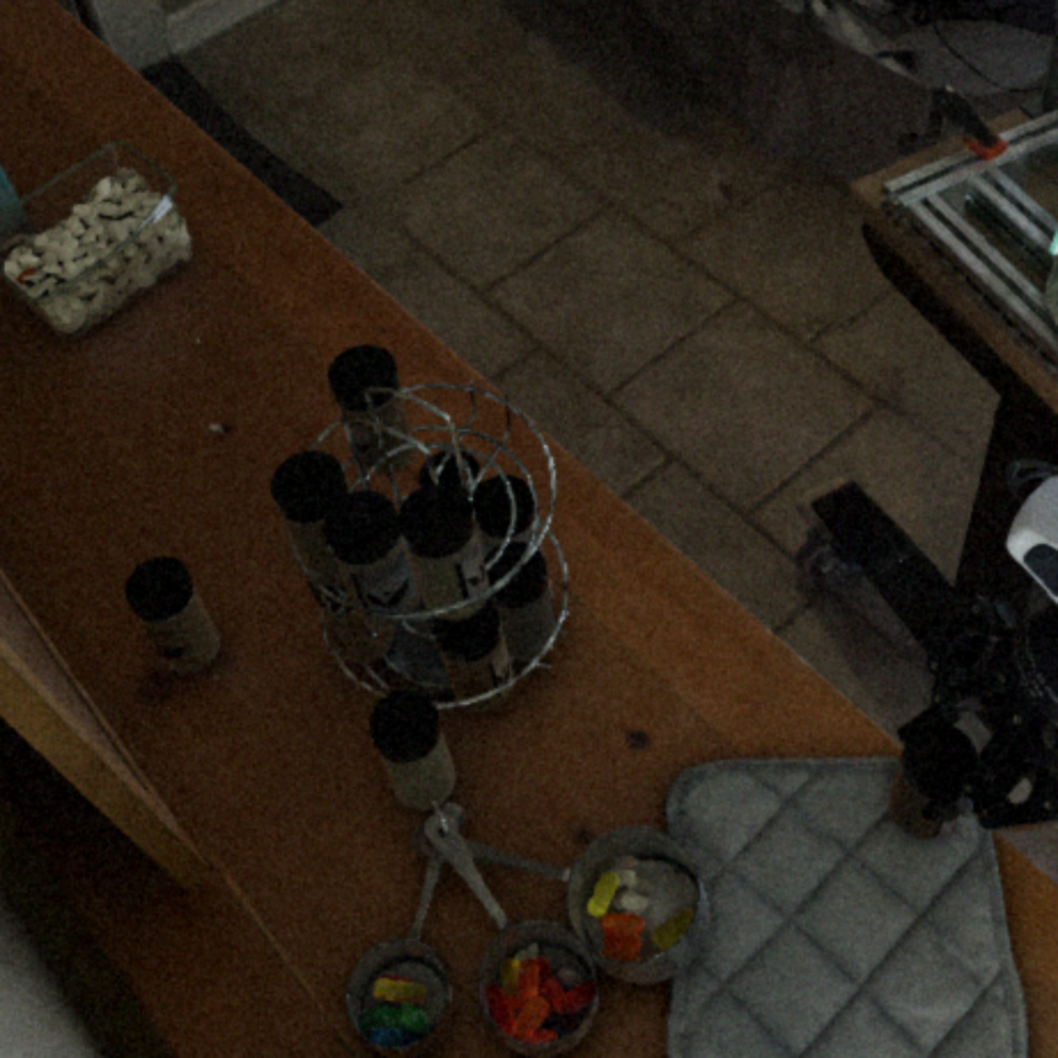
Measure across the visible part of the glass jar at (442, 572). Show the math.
Physical size: about 4.2 cm
Opposite edges: (417, 580), (483, 560)
Apparent size = sqrt((483 - 417)^2 + (580 - 560)^2) = 69 px
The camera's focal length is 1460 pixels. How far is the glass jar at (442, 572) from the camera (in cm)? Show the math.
Depth = focal length * physical size / apparent size = 1460 * 4.2 / 69 = 88.9 cm
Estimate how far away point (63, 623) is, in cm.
110.8
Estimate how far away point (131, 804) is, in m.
0.86
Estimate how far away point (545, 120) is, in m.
2.75
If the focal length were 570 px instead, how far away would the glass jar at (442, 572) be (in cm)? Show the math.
Depth = focal length * physical size / apparent size = 570 * 4.2 / 69 = 34.7 cm
